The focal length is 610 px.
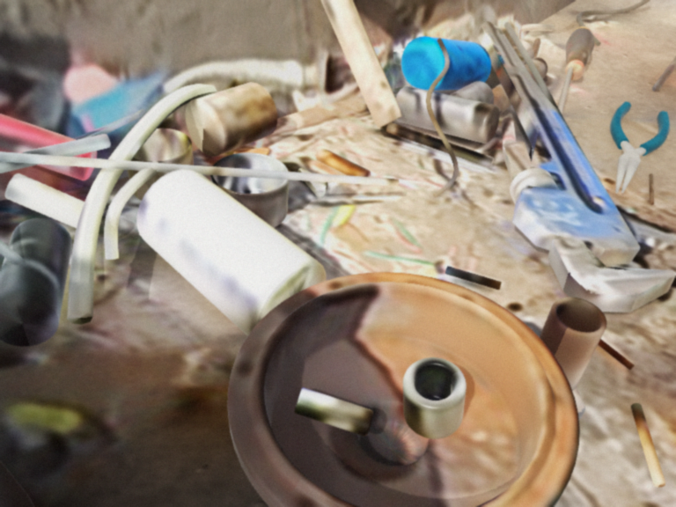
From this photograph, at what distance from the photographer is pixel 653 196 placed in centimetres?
51.3

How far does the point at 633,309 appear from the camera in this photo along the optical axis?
15.57 inches

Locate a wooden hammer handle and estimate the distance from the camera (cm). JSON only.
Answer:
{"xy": [385, 104], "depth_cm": 53.6}

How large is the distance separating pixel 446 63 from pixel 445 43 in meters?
0.041

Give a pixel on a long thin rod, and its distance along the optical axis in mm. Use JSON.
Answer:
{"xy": [87, 162], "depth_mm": 387}

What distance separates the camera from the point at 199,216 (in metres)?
0.367

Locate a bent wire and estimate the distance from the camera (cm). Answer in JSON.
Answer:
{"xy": [435, 84], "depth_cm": 51.2}

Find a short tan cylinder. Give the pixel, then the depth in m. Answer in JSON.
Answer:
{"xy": [248, 102], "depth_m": 0.507}

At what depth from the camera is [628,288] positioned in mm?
389

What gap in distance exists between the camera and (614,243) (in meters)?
0.432

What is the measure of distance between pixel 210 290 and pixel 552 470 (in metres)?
0.204

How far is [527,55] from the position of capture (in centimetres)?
61.2

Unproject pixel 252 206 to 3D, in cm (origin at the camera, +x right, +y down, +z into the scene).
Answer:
(-6.0, -3.3, 43.0)

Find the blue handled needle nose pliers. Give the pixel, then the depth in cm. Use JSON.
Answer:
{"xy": [623, 166], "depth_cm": 53.9}

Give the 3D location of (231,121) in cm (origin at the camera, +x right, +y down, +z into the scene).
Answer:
(-8.6, -10.6, 49.3)

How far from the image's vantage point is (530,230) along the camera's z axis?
44.0 centimetres

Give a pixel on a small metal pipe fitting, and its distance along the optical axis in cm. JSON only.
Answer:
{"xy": [426, 382], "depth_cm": 30.6}

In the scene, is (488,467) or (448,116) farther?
(448,116)

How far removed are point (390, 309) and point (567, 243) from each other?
0.163 metres

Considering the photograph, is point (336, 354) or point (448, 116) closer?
point (336, 354)

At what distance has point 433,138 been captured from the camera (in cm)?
54.4

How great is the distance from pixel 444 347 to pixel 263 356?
108 mm

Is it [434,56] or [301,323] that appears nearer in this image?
[301,323]
